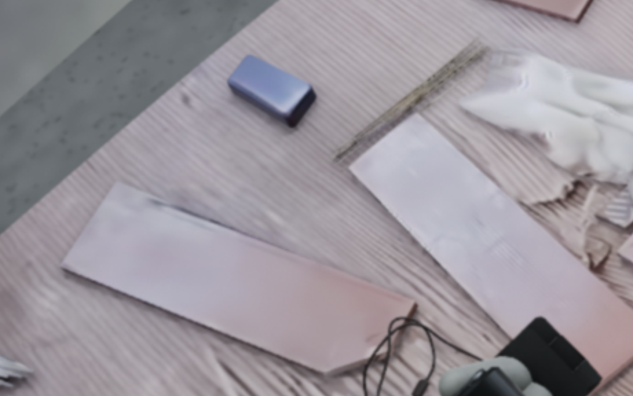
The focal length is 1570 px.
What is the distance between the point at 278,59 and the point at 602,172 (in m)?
0.513

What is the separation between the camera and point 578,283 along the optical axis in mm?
1665

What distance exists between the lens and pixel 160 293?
1.869 m

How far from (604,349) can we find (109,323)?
60.9cm

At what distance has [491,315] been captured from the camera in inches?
66.20

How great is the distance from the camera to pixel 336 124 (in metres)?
1.948

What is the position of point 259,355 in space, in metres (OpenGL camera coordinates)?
(-0.063, -0.176, -1.772)

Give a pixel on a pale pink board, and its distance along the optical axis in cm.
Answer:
(158, 244), 191.9 cm

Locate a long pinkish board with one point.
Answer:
[597,321]

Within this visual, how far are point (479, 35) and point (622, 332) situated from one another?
506mm

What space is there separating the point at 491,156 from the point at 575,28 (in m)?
0.216

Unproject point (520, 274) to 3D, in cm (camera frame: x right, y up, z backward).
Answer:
(22.2, -8.3, -170.0)

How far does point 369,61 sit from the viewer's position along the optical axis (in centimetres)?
199.8

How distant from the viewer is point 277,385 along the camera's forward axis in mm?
1738

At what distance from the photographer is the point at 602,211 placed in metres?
1.711

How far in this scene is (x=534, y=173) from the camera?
70.50 inches
